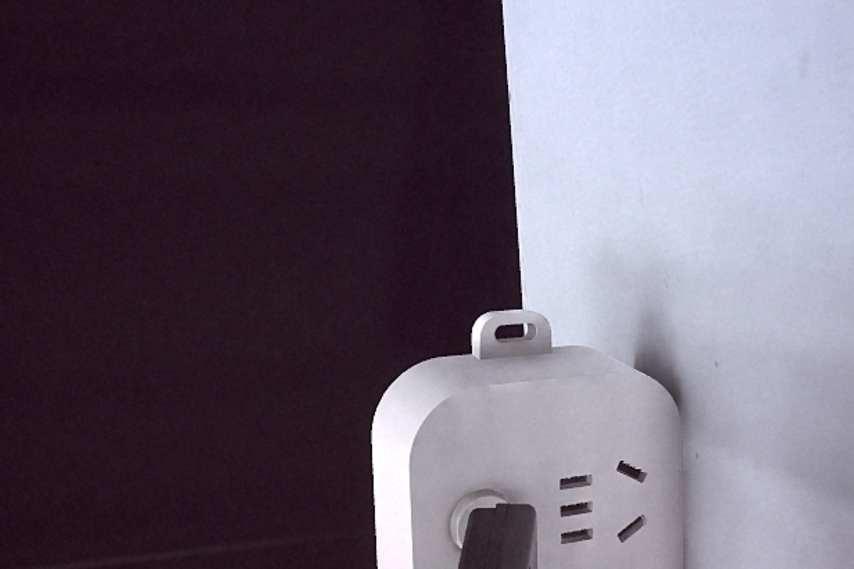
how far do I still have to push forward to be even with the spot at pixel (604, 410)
4.4 cm forward.
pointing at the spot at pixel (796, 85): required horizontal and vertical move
Roughly 5.1 cm right and 8.5 cm up.
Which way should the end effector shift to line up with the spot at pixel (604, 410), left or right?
It's right for the spot at pixel (604, 410).
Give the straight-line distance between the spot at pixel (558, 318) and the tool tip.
It measures 13.8 cm.
